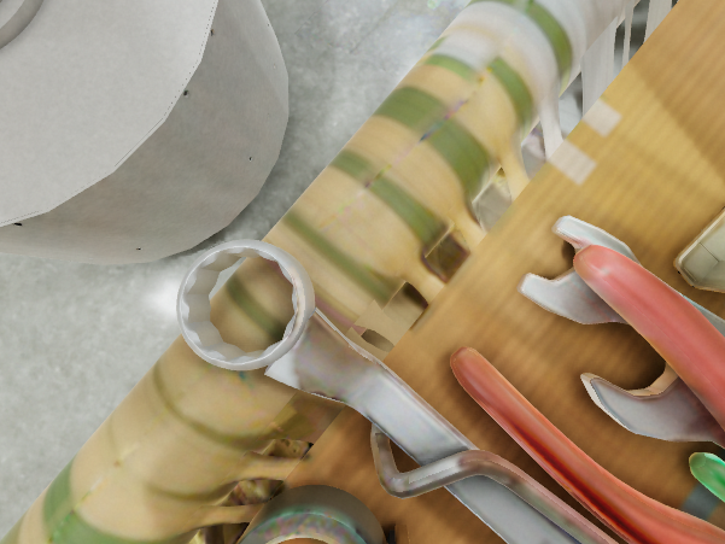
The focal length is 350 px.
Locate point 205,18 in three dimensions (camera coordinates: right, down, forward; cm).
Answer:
(-14.1, -23.4, 33.7)

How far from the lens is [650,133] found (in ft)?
0.417

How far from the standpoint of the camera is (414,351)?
0.423 feet

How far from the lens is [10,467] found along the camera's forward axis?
605 mm

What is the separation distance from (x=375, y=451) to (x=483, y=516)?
35 millimetres

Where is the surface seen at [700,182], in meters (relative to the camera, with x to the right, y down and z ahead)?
(0.133, -0.035, 0.124)

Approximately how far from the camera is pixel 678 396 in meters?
0.107

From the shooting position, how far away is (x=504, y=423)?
0.365 ft

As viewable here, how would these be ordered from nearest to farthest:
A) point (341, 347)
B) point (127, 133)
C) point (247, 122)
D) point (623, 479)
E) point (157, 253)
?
point (341, 347) → point (623, 479) → point (127, 133) → point (247, 122) → point (157, 253)

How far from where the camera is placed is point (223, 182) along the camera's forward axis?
464mm

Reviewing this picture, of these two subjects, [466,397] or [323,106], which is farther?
[323,106]

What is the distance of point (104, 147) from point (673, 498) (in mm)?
447

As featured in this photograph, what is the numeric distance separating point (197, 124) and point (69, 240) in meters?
0.187

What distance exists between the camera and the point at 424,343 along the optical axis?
0.423 ft

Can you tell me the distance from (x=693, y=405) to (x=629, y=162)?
9.0cm

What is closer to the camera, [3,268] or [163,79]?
[163,79]

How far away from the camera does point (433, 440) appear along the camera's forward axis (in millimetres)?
100
